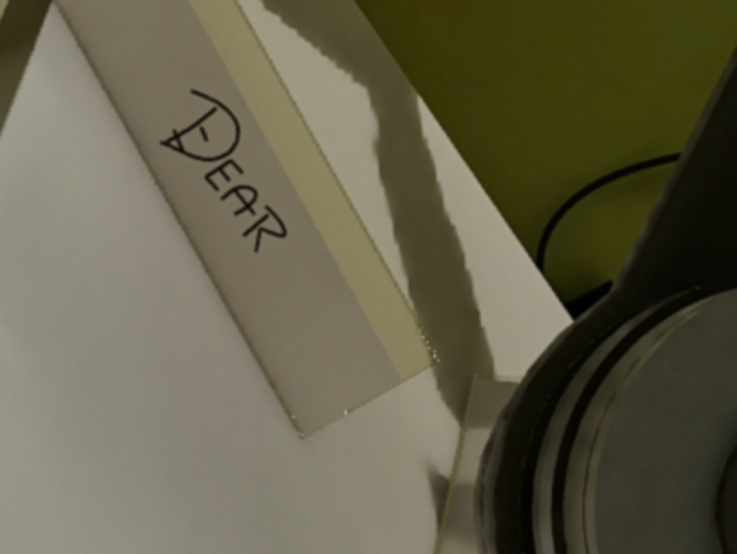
What is the depth value of the dear name plate stand seen at 196,97?
Answer: approx. 1.25m
What is the depth value of the surface at 494,326?
Answer: approx. 1.54m
What is the depth value of the surface at 409,133?
Answer: approx. 1.57m
What is the depth value of the surface at 345,177?
Answer: approx. 1.45m
What is the depth value of the surface at 434,251?
Answer: approx. 1.51m
What is the depth value of the surface at 206,293?
Answer: approx. 1.23m
Need depth of the surface at 24,164 from the camera.
Answer: approx. 1.14m
What's the distance from my viewpoint to the surface at 111,242?
Answer: approx. 1.18m
